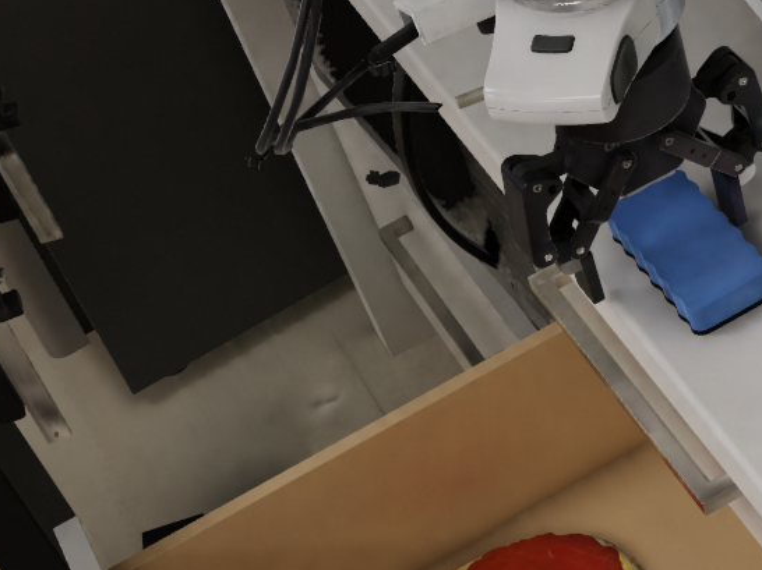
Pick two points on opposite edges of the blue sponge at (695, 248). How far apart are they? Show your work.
Physical span ≈ 5.5 cm
Opposite edges: (652, 285), (728, 221)
Span in the image = √((728 - 652)² + (285 - 221)²) = 99 px
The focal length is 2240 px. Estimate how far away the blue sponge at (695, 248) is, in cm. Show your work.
Depth = focal length · physical span / span in the image = 2240 · 5.5 / 99 = 124.4 cm
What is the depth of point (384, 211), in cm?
226.1
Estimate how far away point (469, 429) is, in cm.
158.9
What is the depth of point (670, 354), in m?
1.203
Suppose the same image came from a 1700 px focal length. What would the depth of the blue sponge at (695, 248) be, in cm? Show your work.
Depth = focal length · physical span / span in the image = 1700 · 5.5 / 99 = 94.4 cm
